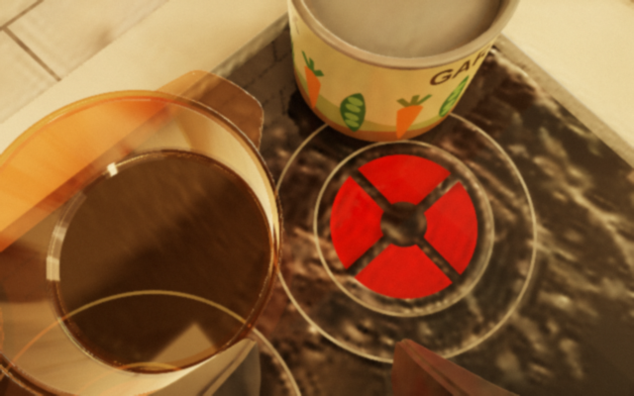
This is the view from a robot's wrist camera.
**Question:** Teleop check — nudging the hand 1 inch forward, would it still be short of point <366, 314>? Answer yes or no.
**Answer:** yes

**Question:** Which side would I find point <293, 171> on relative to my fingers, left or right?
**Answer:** left

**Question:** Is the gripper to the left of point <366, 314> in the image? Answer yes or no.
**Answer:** yes

